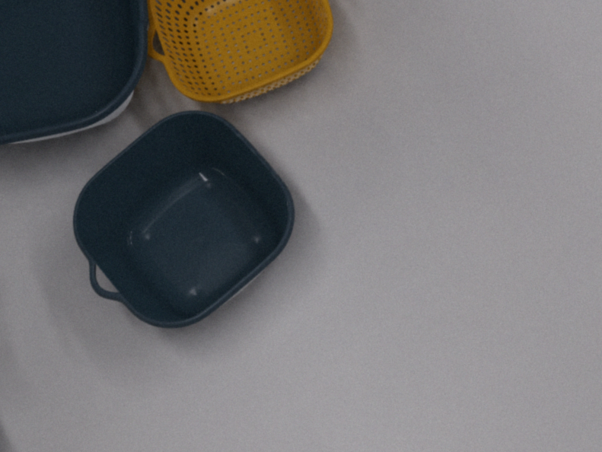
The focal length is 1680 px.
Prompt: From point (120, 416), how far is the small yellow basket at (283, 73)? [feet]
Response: 1 foot.

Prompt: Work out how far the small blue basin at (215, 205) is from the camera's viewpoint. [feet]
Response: 4 feet.

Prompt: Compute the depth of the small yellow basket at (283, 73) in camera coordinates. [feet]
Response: 4 feet.

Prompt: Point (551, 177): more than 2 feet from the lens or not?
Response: Yes.

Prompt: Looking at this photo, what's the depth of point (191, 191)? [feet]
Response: 4 feet.

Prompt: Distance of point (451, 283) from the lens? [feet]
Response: 4 feet.

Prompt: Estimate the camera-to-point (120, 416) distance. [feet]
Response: 4 feet.

